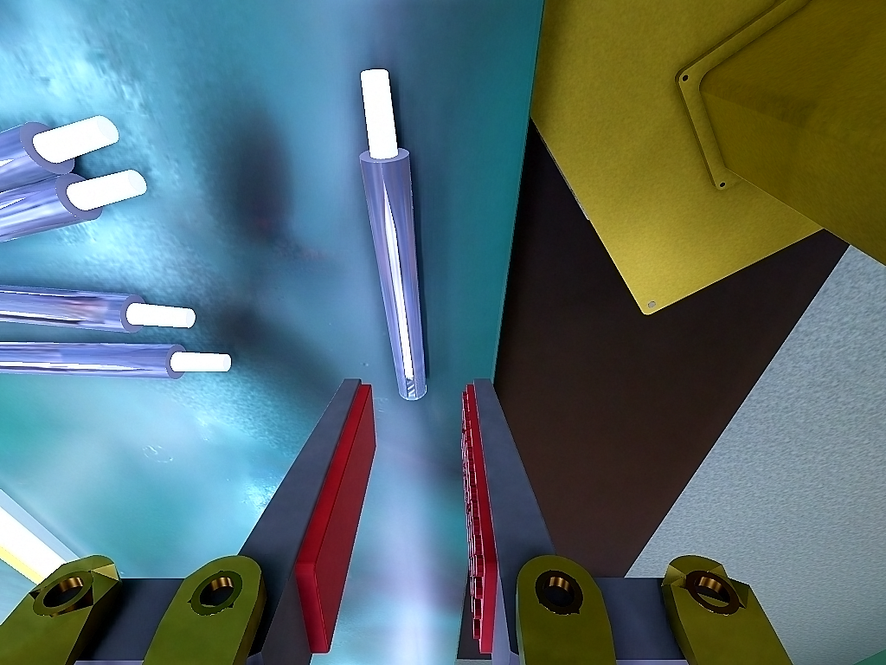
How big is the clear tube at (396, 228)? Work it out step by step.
Physical size ~ 13.0 cm
Opposite edges: (370, 70), (424, 394)
Apparent size = sqrt((424 - 370)**2 + (394 - 70)**2) = 328 px
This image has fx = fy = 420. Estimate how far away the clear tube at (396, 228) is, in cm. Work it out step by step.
Distance = focal length * physical size / apparent size = 420 * 13.0 / 328 = 16.6 cm
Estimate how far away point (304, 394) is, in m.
0.218
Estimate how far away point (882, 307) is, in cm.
107.6
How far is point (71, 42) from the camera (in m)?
0.125
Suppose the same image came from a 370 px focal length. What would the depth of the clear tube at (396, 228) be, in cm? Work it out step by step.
Distance = focal length * physical size / apparent size = 370 * 13.0 / 328 = 14.7 cm
